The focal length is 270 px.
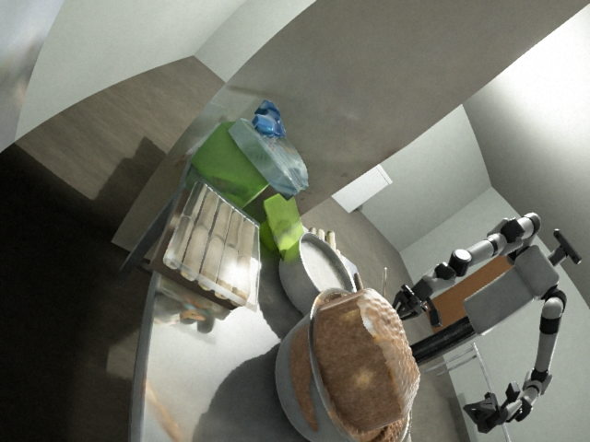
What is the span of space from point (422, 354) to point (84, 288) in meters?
1.40

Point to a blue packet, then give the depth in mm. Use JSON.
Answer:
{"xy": [272, 117], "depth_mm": 520}

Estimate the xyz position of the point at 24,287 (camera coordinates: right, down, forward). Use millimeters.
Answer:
(-840, 208, 500)

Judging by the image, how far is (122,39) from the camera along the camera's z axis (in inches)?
38.92

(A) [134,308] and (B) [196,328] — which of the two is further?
(A) [134,308]

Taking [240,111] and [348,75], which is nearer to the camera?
[348,75]

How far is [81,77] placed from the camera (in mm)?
897

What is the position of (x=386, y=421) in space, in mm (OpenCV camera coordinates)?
(122, 267, 270)

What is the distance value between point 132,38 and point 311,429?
1849mm

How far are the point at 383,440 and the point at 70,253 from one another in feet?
3.42

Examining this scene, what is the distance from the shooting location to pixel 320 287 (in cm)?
52.6

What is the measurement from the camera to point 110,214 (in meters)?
0.95

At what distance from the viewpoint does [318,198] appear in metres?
0.89

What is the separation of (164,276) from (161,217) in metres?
0.37

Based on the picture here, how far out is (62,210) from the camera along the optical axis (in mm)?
751

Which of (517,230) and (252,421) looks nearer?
(252,421)

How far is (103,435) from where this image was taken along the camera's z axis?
0.45 m

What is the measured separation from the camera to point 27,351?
41.1 centimetres
